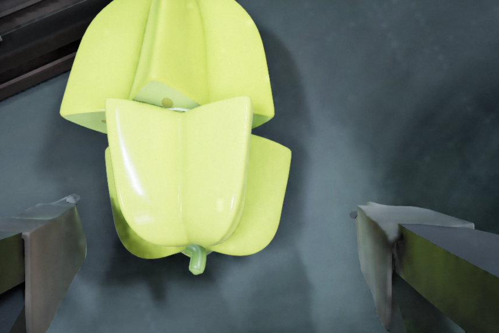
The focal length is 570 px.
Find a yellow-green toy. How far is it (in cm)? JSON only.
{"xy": [166, 198], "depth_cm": 12.6}
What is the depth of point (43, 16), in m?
0.17
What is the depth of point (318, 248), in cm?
16.5
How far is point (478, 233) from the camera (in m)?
0.10
